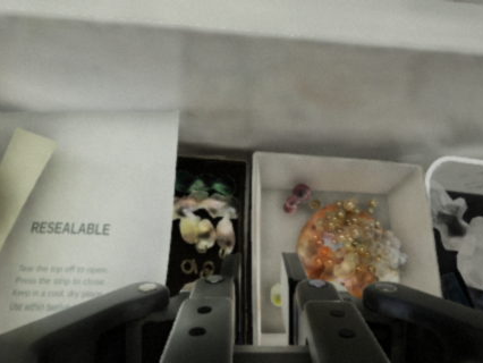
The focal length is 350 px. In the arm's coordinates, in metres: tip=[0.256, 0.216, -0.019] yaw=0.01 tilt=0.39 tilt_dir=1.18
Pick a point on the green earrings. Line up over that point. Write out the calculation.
Green earrings: at (229, 188)
Going straight down, the gripper lands at: (244, 279)
Gap right in the image: about -0.009 m
Gap up in the image: about 0.054 m
Image right, in the arm's axes = (cos(yaw), sin(yaw)) = (cos(0.01), sin(0.01)) = (1.000, 0.010)
Image up, in the arm's axes = (-sin(yaw), cos(yaw)) = (-0.010, 1.000)
Move = gap right * image right + gap up * image up = -0.009 * (1.000, 0.010) + 0.054 * (-0.010, 1.000) = (-0.010, 0.054) m
New position = tip + move = (0.256, 0.216) + (-0.010, 0.054) = (0.246, 0.270) m
Length of the move = sqrt((-0.010)^2 + 0.054^2) = 0.055 m
Lined up to begin with (within 0.02 m)? 0.055 >= 0.02, so no
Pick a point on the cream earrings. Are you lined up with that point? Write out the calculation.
Cream earrings: at (193, 229)
Going straight down, the gripper lands at: (244, 279)
Gap right in the image: about -0.031 m
Gap up in the image: about 0.027 m
Image right, in the arm's axes = (cos(yaw), sin(yaw)) = (cos(0.01), sin(0.01)) = (1.000, 0.010)
Image up, in the arm's axes = (-sin(yaw), cos(yaw)) = (-0.010, 1.000)
Move = gap right * image right + gap up * image up = -0.031 * (1.000, 0.010) + 0.027 * (-0.010, 1.000) = (-0.031, 0.027) m
New position = tip + move = (0.256, 0.216) + (-0.031, 0.027) = (0.225, 0.243) m
Length of the move = sqrt((-0.031)^2 + 0.027^2) = 0.041 m
Lined up (within 0.02 m)? 0.041 >= 0.02, so no
